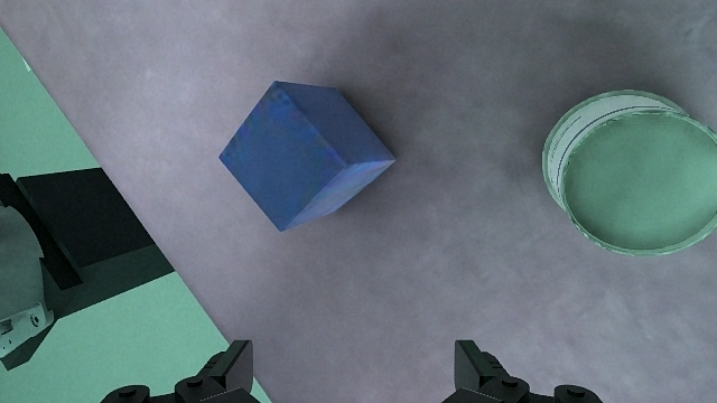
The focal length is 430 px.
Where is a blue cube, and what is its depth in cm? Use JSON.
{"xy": [304, 153], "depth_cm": 25.6}
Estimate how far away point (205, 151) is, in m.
0.39
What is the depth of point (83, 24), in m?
0.43
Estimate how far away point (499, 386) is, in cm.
13.7
